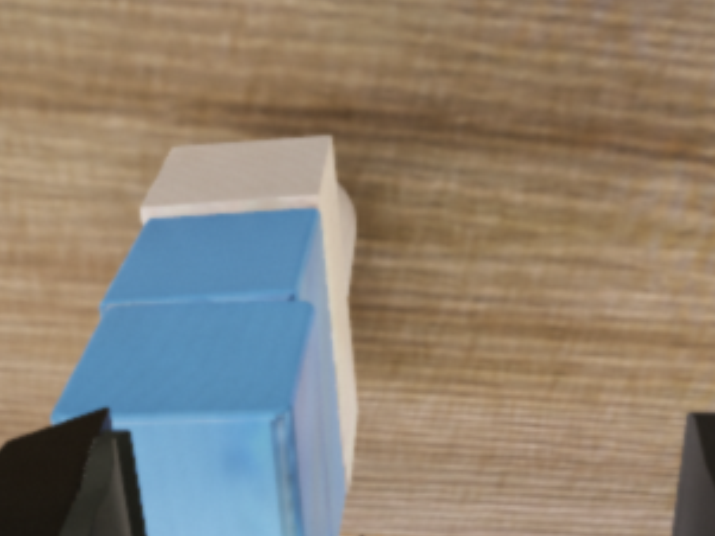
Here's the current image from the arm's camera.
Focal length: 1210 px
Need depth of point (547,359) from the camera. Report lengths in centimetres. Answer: I'd estimate 28.0 centimetres.
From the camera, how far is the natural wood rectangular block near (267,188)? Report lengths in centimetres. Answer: Its depth is about 20.3 centimetres.
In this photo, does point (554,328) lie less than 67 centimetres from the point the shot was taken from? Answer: yes
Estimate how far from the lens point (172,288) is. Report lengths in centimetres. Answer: The camera is 17.7 centimetres from point (172,288).
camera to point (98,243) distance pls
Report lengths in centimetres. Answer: Around 27.2 centimetres.
